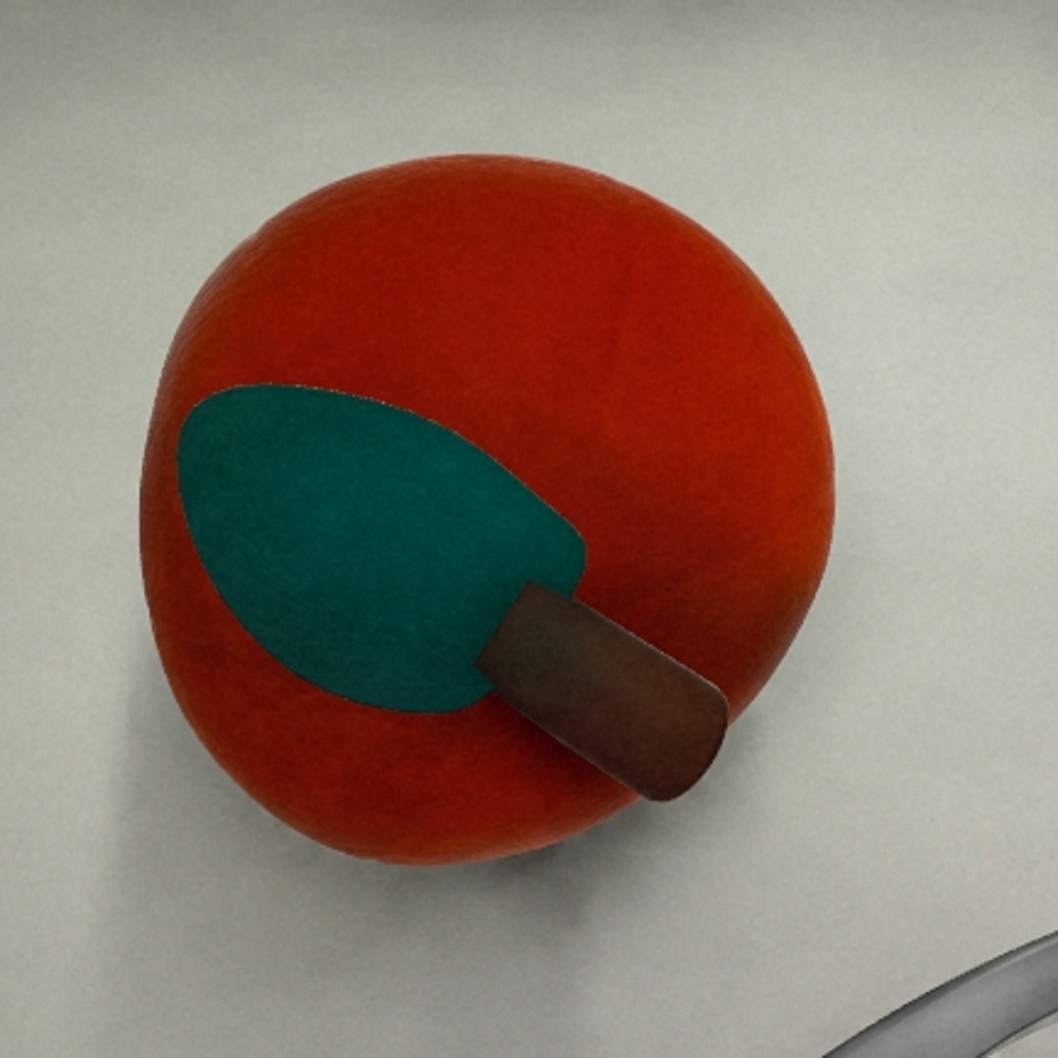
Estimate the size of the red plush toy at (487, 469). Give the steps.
Physical size ≈ 7.2 cm
Edge pixels: (487, 154), (487, 859)
Size in pixels = 859 - 154 = 705 px
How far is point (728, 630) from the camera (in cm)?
15.5
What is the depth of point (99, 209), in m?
0.269
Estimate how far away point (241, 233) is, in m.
0.262
